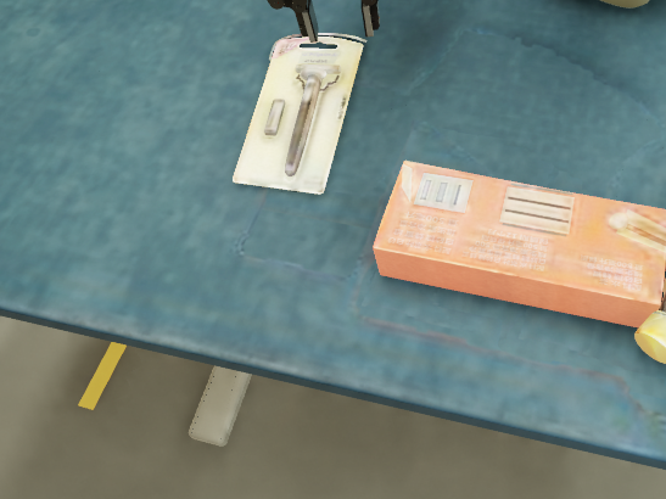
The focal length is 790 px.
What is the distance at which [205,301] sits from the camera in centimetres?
71.3

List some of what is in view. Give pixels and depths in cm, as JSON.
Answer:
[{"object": "orange red box", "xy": [514, 244], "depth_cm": 62.9}, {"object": "razor", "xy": [312, 132], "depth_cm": 77.9}]

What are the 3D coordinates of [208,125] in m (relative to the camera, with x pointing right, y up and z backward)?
(-0.126, 0.125, -0.812)

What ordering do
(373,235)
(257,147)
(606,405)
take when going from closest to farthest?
(606,405)
(373,235)
(257,147)

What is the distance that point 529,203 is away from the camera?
2.107 feet

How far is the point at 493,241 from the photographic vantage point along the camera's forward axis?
63.3cm

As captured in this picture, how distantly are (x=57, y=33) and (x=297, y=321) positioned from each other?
1.564 ft

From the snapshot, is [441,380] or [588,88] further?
[588,88]

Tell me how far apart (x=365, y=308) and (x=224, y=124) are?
25.8 cm

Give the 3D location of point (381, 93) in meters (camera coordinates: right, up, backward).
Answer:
(0.049, 0.157, -0.793)

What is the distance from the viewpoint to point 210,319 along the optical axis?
70.4 centimetres

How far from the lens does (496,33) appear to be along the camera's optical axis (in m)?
0.804

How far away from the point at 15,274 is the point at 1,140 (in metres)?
0.170

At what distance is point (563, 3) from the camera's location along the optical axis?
0.808m

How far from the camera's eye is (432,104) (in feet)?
2.543

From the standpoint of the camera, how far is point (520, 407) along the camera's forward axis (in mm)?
615

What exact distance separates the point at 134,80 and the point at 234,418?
0.755 m

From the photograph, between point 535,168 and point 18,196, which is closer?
point 535,168
